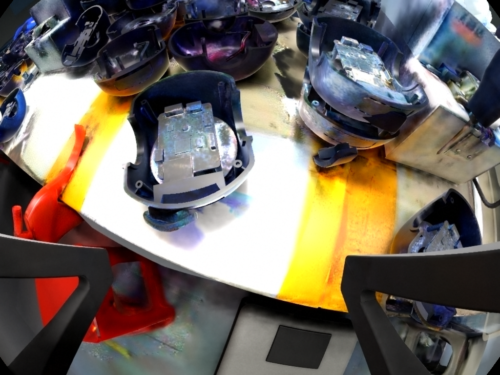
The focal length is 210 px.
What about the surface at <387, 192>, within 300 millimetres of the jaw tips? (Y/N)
Y.
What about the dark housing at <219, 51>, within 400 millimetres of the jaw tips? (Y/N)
Y.
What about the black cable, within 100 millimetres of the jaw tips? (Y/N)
N.
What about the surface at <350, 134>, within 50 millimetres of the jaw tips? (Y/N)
N.
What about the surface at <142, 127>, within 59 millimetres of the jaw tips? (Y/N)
N.
